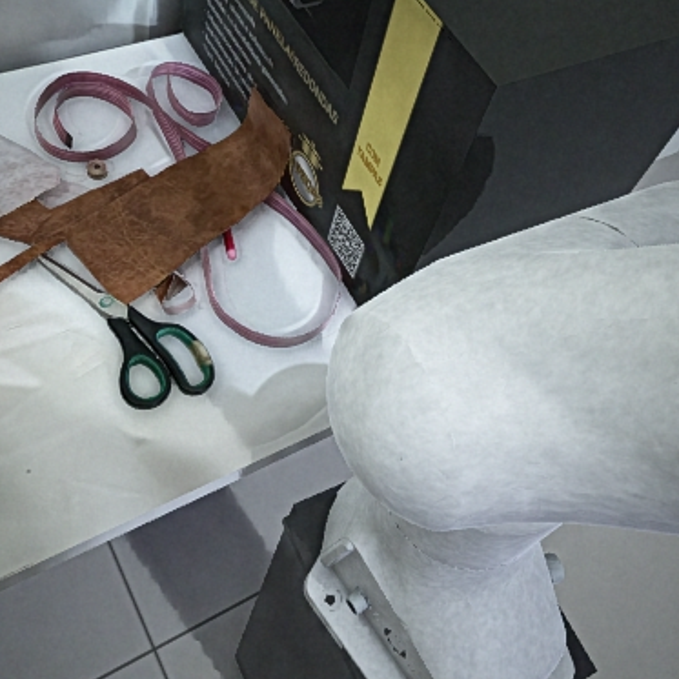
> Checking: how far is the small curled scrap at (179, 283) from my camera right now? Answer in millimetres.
728 millimeters.
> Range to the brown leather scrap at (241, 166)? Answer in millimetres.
788 millimeters.
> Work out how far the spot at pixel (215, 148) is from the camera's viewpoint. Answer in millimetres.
795 millimeters.
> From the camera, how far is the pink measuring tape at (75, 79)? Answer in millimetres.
826 millimeters.
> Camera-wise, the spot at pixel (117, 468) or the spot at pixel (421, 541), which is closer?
The spot at pixel (421, 541).
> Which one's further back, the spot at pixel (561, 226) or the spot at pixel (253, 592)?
The spot at pixel (253, 592).
